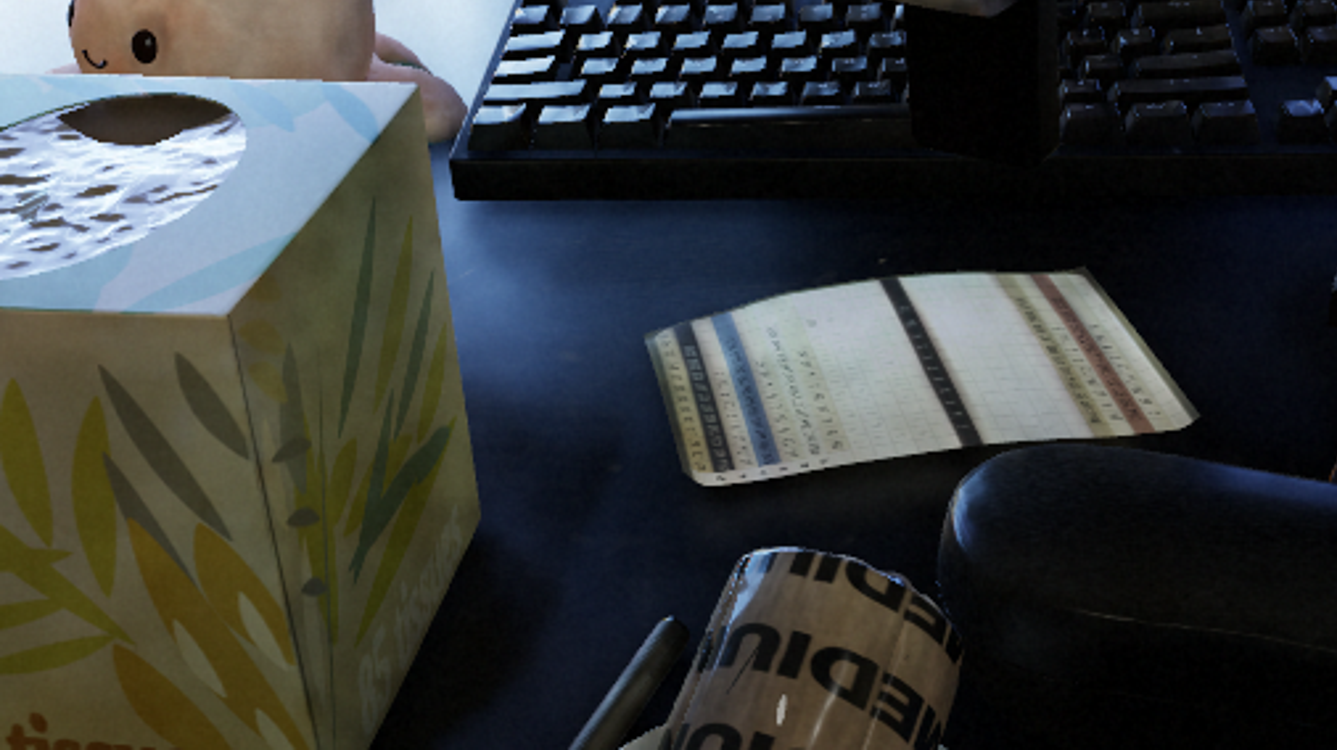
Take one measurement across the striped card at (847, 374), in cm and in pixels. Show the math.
Real size ≈ 14.9 cm
Edges: (663, 397), (1140, 339)
Size in pixels = √((1140 - 663)² + (397 - 339)²) = 481 px
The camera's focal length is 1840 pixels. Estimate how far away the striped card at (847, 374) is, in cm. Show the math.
Depth = focal length · real size / size in pixels = 1840 · 14.9 / 481 = 57.0 cm
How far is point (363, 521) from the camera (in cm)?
41.3
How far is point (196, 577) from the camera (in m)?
0.374
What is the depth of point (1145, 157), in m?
0.648
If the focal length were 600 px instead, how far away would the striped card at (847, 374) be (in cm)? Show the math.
Depth = focal length · real size / size in pixels = 600 · 14.9 / 481 = 18.6 cm
